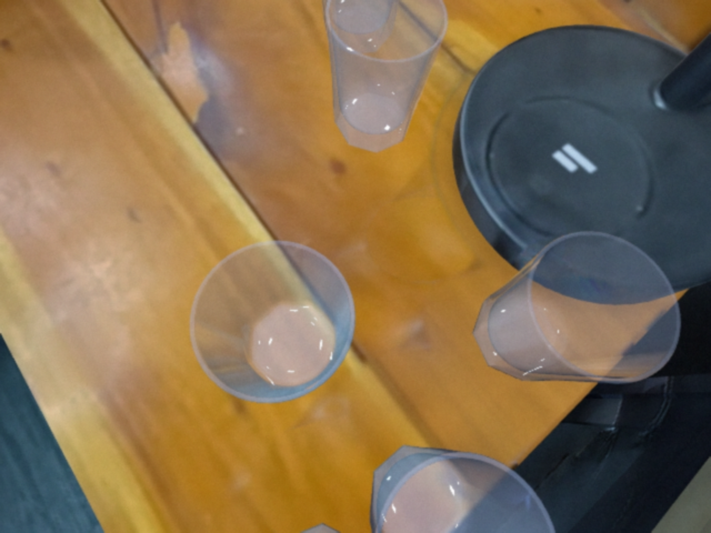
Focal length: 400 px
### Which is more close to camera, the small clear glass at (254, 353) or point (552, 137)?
the small clear glass at (254, 353)

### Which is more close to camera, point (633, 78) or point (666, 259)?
point (666, 259)

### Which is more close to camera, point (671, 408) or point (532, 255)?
point (532, 255)

